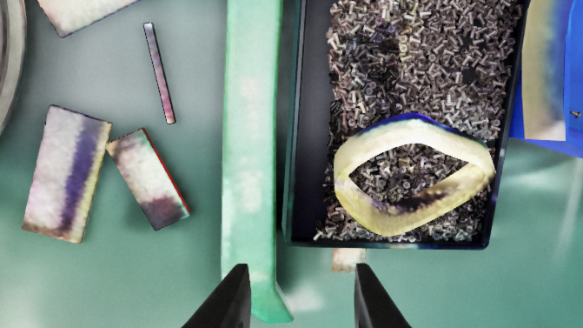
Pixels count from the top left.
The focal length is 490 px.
In this image, is the small rectangular block at pixel column 129, row 149 less than 10 inches from the tips of the fingers? Return a boolean. True
Tell me if the tool tip is pointed at the tape roll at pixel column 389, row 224 with no more than 1 inch of miss. Return a boolean. False
Is the blue screw bin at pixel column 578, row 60 on the left or right of the gripper as seen in the photo? Right
I want to know how far the tape roll is from the camera. Report lengths in inches. 8.9 inches
Relative to my gripper, is the striped rectangular block at pixel column 66, row 132 on the left or the right? Left
